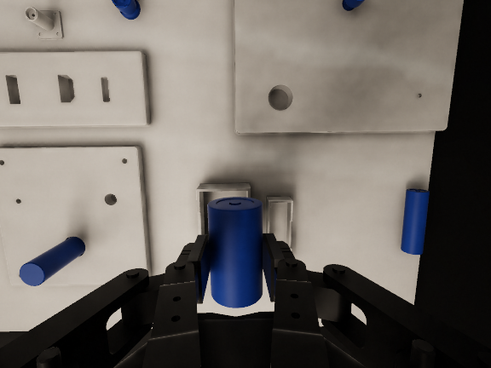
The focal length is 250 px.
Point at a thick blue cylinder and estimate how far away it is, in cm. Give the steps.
Location: (232, 264)
Edge pixels: (234, 196), (234, 308)
Size in the image = 308 − 196 = 112 px
Actual size ≈ 6.4 cm
Distance = focal length × actual size ÷ size in the image = 250 × 6.4 ÷ 112 = 14.3 cm
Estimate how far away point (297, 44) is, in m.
0.17
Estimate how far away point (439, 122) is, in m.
0.17
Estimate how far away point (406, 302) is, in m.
0.08
